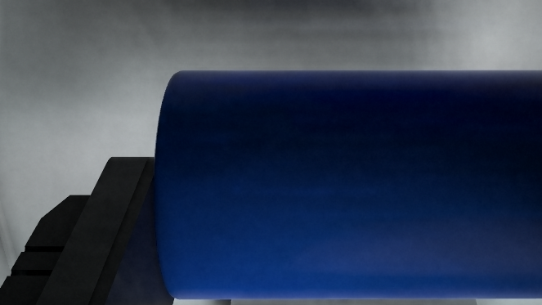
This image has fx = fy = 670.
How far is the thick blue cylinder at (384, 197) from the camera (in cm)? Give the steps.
Physical span ≈ 3.1 cm
Edge pixels: (384, 70), (384, 299)
Apparent span = 299 - 70 = 229 px
Distance from the camera = focal length * physical span / apparent span = 670 * 3.1 / 229 = 9.1 cm
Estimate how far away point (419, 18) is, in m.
0.122
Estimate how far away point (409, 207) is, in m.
0.083
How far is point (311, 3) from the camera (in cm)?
12.0
